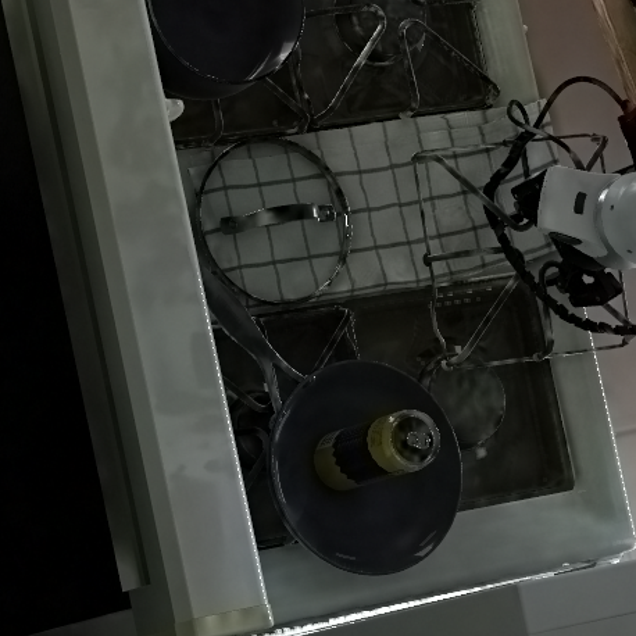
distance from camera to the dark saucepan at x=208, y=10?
3.51 m, roughly.

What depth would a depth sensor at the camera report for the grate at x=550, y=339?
The camera is 3.58 m from the grate at x=550, y=339.

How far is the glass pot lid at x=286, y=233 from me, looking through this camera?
It's about 3.53 m away.

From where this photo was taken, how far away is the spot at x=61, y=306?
About 3.34 m from the camera.

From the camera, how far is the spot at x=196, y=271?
I'd say 3.19 m.

